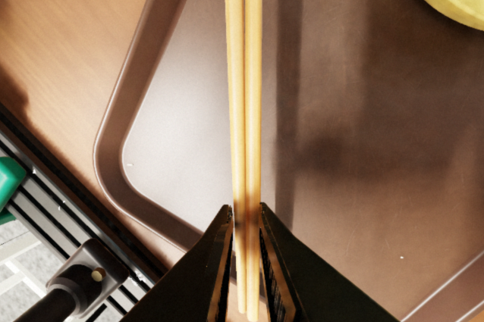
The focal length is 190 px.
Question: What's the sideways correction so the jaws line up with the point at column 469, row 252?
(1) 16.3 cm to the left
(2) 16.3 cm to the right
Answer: 2

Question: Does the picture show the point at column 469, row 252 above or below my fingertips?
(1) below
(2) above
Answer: 1

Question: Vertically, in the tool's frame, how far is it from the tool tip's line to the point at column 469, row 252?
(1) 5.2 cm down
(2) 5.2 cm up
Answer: 1

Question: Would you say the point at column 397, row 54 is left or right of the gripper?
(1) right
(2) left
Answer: 1

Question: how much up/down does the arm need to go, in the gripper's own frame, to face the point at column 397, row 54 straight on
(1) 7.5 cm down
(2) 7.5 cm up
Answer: 2

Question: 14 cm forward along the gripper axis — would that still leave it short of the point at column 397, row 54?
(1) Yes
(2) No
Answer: 2

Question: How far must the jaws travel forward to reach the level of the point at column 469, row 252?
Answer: 1.4 cm

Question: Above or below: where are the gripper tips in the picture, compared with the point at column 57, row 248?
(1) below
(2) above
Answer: 2

